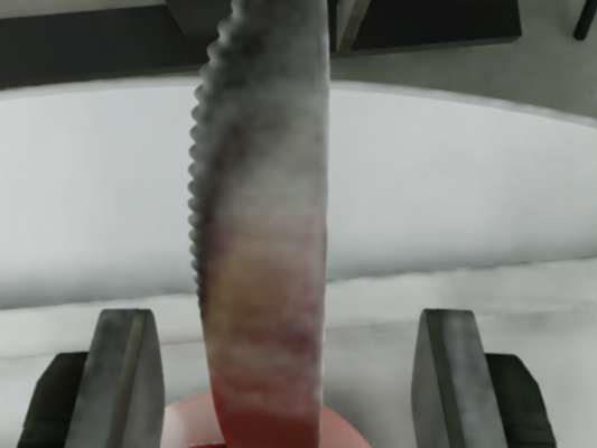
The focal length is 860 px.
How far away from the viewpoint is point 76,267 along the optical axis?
23.6 cm

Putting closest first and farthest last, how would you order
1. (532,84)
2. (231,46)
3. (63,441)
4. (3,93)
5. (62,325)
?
1. (231,46)
2. (63,441)
3. (62,325)
4. (3,93)
5. (532,84)

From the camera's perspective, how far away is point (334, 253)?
237mm

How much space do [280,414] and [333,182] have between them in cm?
11.0

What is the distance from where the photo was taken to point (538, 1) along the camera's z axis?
0.96m

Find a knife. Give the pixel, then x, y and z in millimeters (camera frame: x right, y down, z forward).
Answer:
(249,224), at (-6, 0, 102)

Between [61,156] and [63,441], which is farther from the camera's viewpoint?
[61,156]

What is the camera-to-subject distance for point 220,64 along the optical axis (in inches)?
3.34

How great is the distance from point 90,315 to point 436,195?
98 mm

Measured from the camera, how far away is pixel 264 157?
9.4 cm

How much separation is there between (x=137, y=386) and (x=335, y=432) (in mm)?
104

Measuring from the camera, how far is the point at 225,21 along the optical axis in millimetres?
81

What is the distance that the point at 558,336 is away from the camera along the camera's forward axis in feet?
0.77

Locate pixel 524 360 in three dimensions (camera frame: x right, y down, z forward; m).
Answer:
(0.062, 0.037, 0.234)

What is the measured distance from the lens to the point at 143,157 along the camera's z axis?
0.23 meters

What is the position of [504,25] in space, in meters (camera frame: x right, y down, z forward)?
(0.205, -0.198, 0.856)

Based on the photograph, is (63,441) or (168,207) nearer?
(63,441)

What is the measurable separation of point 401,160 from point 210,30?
1.994 feet
